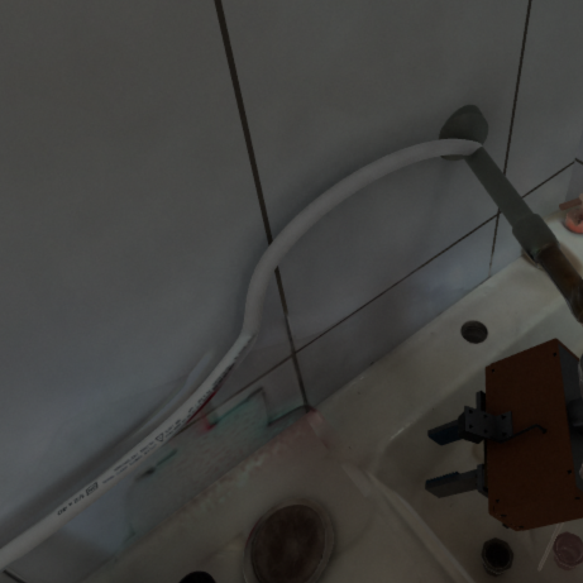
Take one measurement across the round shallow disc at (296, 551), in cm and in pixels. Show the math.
True size ~ 8.7 cm
Edge pixels: (251, 528), (326, 566)
Size in the image = sqrt((326 - 251)**2 + (566 - 528)**2) = 84 px
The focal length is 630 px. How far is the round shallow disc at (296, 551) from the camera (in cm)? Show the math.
Distance from the camera = focal length * true size / size in the image = 630 * 8.7 / 84 = 65.2 cm
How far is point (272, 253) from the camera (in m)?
0.496
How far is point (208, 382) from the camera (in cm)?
52.8
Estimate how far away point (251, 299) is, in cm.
50.9
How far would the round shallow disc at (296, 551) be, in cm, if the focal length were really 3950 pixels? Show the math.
Distance from the camera = focal length * true size / size in the image = 3950 * 8.7 / 84 = 409.1 cm
